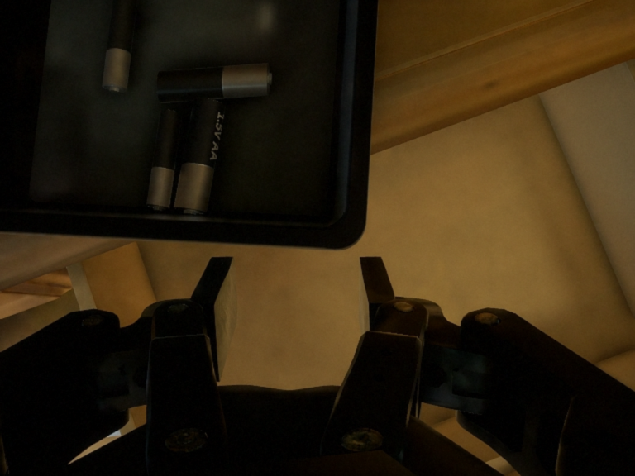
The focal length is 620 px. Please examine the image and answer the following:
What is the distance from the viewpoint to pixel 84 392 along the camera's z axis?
141 mm

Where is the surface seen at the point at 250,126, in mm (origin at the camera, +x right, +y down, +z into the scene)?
(-30, -51, 279)

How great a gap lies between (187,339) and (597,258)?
1.258ft

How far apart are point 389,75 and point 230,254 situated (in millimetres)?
203

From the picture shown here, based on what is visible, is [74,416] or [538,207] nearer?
[74,416]

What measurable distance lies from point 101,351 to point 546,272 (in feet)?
1.19

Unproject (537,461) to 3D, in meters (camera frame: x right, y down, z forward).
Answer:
(0.043, 0.044, 0.122)

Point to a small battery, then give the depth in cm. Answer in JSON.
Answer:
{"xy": [113, 76], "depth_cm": 27.2}

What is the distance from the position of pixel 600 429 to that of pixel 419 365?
0.113 feet

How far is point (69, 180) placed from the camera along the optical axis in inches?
10.90

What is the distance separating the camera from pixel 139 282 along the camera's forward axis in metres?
0.42

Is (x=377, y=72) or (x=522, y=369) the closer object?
(x=522, y=369)

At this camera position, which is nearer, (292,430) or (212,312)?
(292,430)

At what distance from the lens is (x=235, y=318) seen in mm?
189

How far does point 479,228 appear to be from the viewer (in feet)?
1.44

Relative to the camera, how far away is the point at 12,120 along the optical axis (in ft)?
0.89

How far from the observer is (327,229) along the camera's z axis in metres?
0.23

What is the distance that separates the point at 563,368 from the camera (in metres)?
0.12
